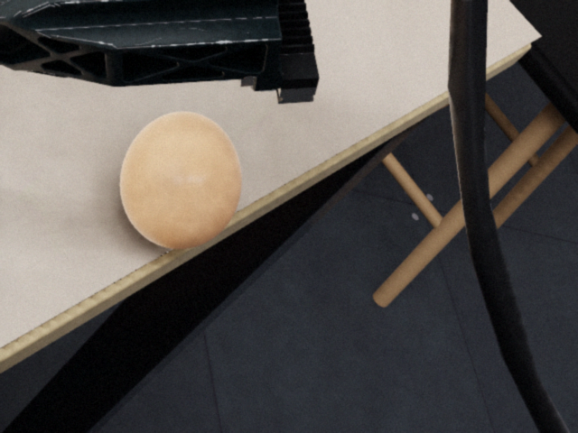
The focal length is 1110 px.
Q: How far does the spot at (x=212, y=29) lie from the point of view of this shot? A rough figure will do.
A: Seen from the camera, the spot at (x=212, y=29) lies at a depth of 25 cm.
Q: So how far away from us is the spot at (x=191, y=13) in this picture? A rough figure will do.
A: From where the picture was taken, the spot at (x=191, y=13) is about 25 cm away.
Q: What is the depth value of the loose brown egg at pixel (x=195, y=164)? A rough figure will do.
A: The loose brown egg at pixel (x=195, y=164) has a depth from the camera of 34 cm.
Q: The loose brown egg at pixel (x=195, y=164) to the spot at (x=461, y=380), how far? A rough figure will do.
A: Measured point to point, the loose brown egg at pixel (x=195, y=164) and the spot at (x=461, y=380) are 141 cm apart.
Q: The spot at (x=461, y=380): less than 76 cm from camera?
A: No
Q: Estimate the distance that separates the spot at (x=87, y=197) and the spot at (x=212, y=29). A rough figure will do.
A: Going straight from the spot at (x=87, y=197) to the spot at (x=212, y=29) covers 13 cm.
